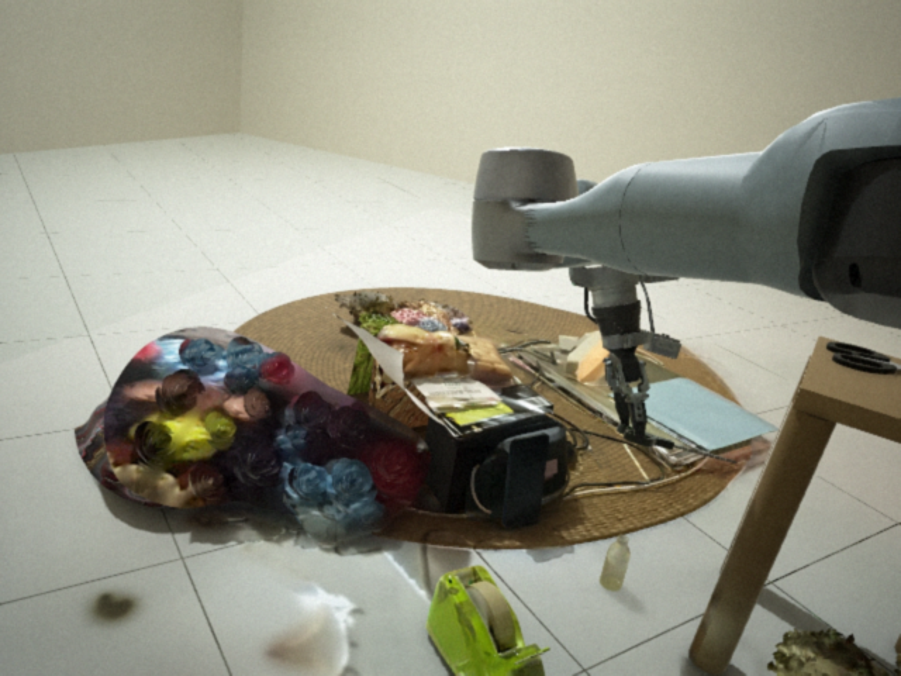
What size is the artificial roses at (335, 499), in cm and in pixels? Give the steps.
True size ≈ 15.2 cm
Opposite edges: (287, 507), (375, 494)
Apparent size = √((375 − 287)² + (507 − 494)²) = 89 px
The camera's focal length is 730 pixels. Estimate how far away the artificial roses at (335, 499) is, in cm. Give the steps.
Distance = focal length × true size / apparent size = 730 × 15.2 / 89 = 124.7 cm
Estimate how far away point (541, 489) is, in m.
1.29
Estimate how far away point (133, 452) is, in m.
1.21
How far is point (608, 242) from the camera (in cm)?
56.0
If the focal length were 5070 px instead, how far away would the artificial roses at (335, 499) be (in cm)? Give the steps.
Distance = focal length × true size / apparent size = 5070 × 15.2 / 89 = 865.9 cm
